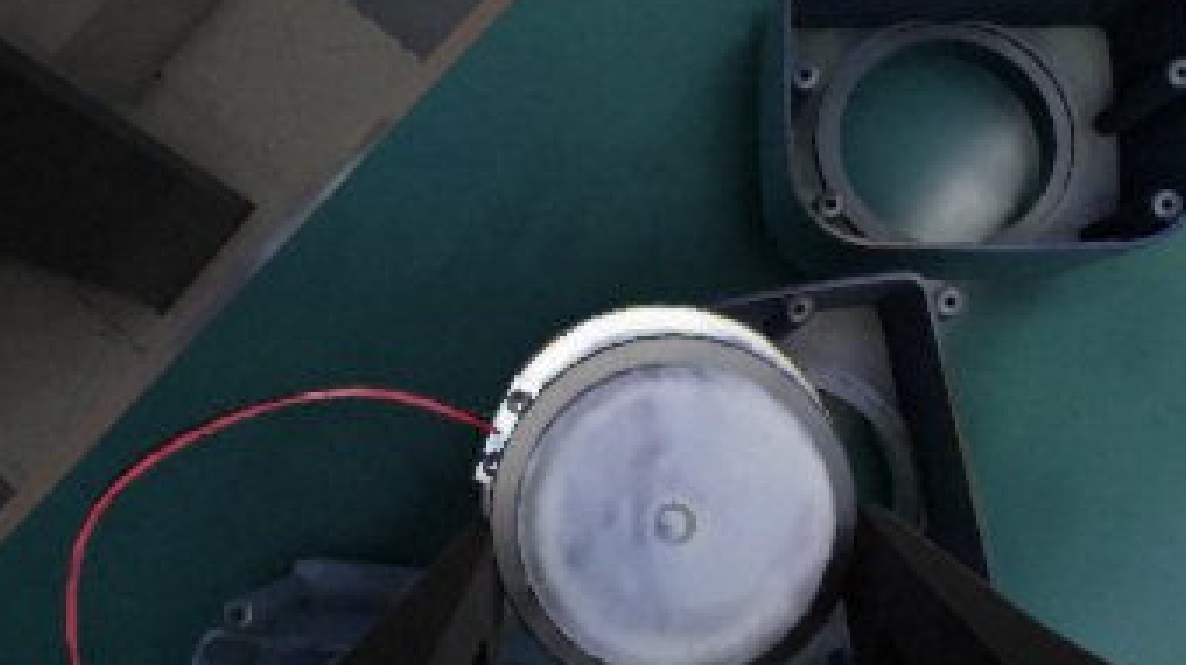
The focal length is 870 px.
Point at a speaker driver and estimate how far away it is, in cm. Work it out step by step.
Position in the image: (652, 481)
Edge pixels: (493, 554), (846, 448)
Apparent size = √((846 - 493)² + (554 - 448)²) = 369 px
Physical size ≈ 4.5 cm
Depth = focal length × physical size / apparent size = 870 × 4.5 / 369 = 10.6 cm
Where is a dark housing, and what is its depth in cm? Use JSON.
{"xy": [1142, 152], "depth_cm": 18.0}
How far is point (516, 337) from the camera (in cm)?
20.1
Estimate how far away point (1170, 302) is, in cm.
19.4
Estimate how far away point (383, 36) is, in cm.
75.6
